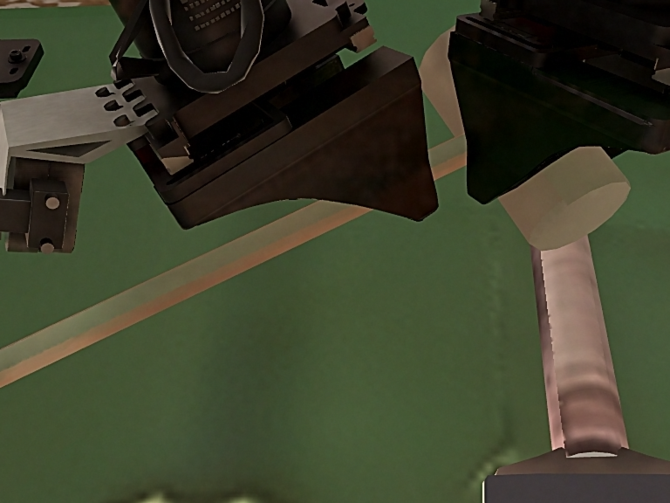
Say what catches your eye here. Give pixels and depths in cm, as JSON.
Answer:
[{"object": "mallet", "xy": [150, 299], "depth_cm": 28.6}]

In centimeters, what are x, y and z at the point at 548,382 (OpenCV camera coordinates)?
(10.8, 6.6, 34.9)

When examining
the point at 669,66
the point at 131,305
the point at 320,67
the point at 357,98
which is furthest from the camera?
the point at 320,67

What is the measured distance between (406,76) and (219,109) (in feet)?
0.220

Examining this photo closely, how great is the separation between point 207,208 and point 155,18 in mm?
62

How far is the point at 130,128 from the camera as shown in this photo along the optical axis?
23.6 centimetres

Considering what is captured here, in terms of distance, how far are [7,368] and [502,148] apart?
21.8 centimetres

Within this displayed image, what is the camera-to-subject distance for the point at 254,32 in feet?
0.618

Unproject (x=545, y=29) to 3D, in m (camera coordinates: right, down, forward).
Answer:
(0.082, -0.087, 0.270)

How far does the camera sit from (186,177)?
0.229 m

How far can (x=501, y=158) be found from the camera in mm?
294

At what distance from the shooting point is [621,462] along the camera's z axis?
305 millimetres

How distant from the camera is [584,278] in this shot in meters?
0.382

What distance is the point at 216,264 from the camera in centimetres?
29.3

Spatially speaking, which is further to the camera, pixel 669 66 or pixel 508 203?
pixel 508 203

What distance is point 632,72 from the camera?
297mm

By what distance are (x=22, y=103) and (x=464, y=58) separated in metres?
0.172
